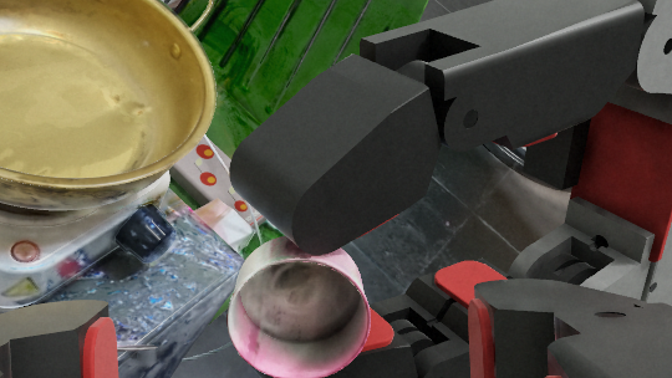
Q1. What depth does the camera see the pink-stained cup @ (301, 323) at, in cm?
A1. 22.7 cm

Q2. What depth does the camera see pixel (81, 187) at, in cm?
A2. 35.5 cm

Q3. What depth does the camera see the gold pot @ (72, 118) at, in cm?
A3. 44.2 cm

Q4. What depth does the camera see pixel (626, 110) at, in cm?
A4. 30.6 cm

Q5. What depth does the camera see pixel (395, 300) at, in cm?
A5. 29.0 cm

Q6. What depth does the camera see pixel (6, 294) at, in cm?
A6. 39.4 cm

